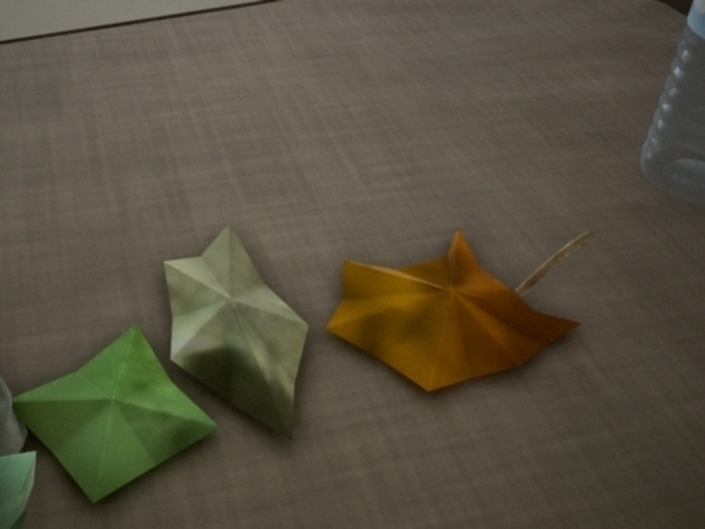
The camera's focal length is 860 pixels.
> width check, the green folded paper at pixel (x=83, y=417) vs 10 centimeters: is it wider
(yes/no)
No
> Estimate how far from the lens the green folded paper at pixel (x=83, y=417) is. In centimeters, please. Reply in plain English.
Estimated at 32.1 centimeters.
> Find the distance between the pale green folded paper at pixel (x=246, y=317) and the camera. In centimeters, please. Reply in plain English.
It's 35.5 centimeters away.
